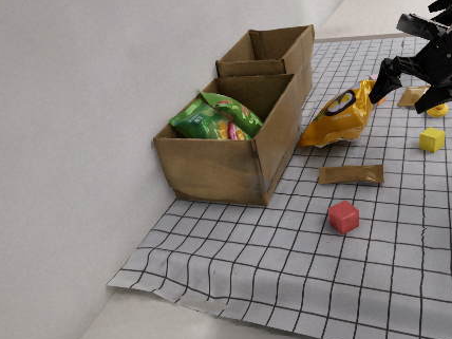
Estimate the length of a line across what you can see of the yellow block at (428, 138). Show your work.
Actual size ≈ 5.1 cm
Endpoints: (419, 136), (443, 143)
Size in the image = √((443 − 419)² + (143 − 136)²) = 25 px
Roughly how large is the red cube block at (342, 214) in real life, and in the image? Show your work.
Actual size ≈ 4.8 cm
Endpoints: (337, 204), (350, 230)
Size in the image = √((350 − 337)² + (230 − 204)²) = 29 px
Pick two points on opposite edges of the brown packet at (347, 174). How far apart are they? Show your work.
Actual size ≈ 12.3 cm
Endpoints: (319, 175), (383, 173)
Size in the image = √((383 − 319)² + (175 − 173)²) = 64 px
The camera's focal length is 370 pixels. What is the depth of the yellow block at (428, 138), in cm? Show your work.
Depth = focal length × actual size / size in the image = 370 × 5.1 / 25 = 75.5 cm
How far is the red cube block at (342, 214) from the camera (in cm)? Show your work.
Depth = focal length × actual size / size in the image = 370 × 4.8 / 29 = 61.2 cm
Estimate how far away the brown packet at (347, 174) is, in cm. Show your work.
Depth = focal length × actual size / size in the image = 370 × 12.3 / 64 = 71.1 cm
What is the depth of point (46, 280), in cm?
50.5
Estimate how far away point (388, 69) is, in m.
0.592
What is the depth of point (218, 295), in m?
0.596
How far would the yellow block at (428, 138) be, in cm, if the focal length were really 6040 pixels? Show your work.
Depth = focal length × actual size / size in the image = 6040 × 5.1 / 25 = 1232.2 cm
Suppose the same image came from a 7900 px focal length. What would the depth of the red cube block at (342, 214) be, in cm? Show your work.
Depth = focal length × actual size / size in the image = 7900 × 4.8 / 29 = 1307.6 cm
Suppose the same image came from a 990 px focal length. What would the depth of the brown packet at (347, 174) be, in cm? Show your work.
Depth = focal length × actual size / size in the image = 990 × 12.3 / 64 = 190.3 cm
